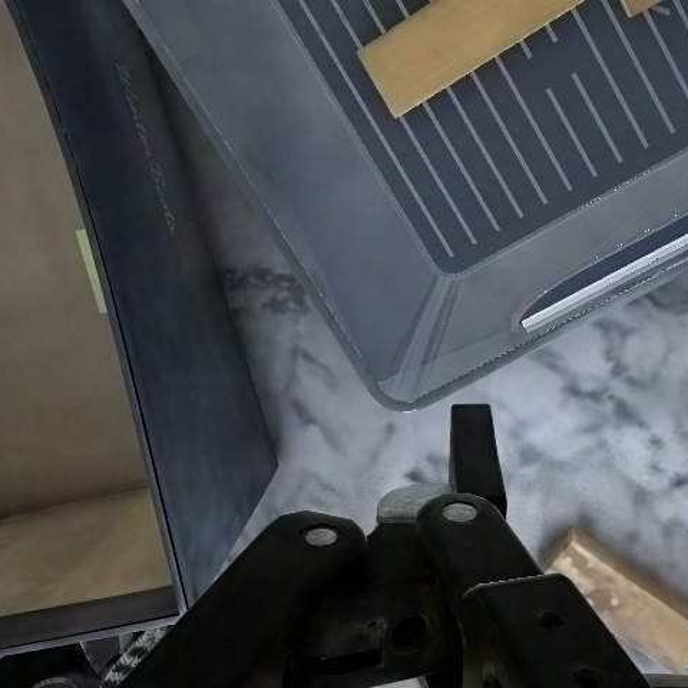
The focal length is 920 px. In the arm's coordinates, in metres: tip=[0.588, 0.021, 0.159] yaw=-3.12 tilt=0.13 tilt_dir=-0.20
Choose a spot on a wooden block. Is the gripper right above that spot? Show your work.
Wooden block: pixel (390, 58)
Spot straight below the gripper: (567, 251)
Offset right in the picture ≈ -0.063 m
Offset up in the picture ≈ 0.067 m
Picture right, in the arm's axes = (cos(yaw), sin(yaw)) = (cos(-3.12), sin(-3.12)) = (-1.000, -0.022)
Picture up, in the arm's axes = (-sin(yaw), cos(yaw)) = (0.022, -1.000)
Move = offset right × picture right + offset up × picture up = -0.063 × (-1.000, -0.022) + 0.067 × (0.022, -1.000) = (0.064, -0.066) m
New position = tip + move = (0.588, 0.021) + (0.064, -0.066) = (0.652, -0.045) m
Length of the move = √(0.064² + (-0.066)²) = 0.092 m
Lined up (within 0.02 m)? 0.092 ≥ 0.02, so no
